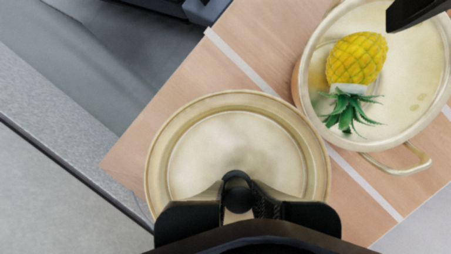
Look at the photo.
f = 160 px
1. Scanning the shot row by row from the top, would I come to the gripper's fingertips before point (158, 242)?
Yes.
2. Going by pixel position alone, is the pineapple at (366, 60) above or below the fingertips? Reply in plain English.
The pineapple at (366, 60) appears above the fingertips in the photo.
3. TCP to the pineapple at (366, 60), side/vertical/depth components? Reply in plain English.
To touch the pineapple, the robot must shift its gripper 143 mm to the right, 126 mm up and 44 mm forward.
